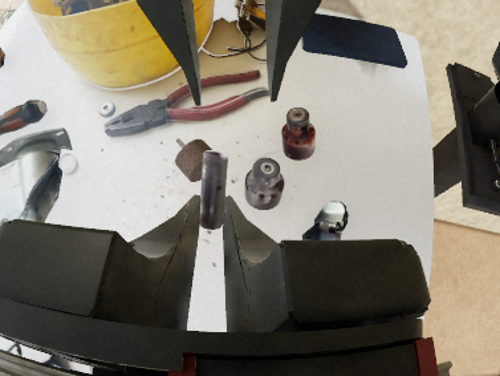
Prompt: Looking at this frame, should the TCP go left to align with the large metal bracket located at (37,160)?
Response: Yes.

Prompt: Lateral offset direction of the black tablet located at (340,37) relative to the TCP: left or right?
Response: My answer: right.

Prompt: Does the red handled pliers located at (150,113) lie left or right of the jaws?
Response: Confirmed: left.

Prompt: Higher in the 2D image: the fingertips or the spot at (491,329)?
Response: The fingertips are higher in the 2D image.

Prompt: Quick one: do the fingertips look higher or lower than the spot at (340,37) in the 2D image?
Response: In the 2D image, the fingertips appear lower than the spot at (340,37).

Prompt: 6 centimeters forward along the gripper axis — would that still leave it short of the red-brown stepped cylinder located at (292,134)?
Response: Yes.

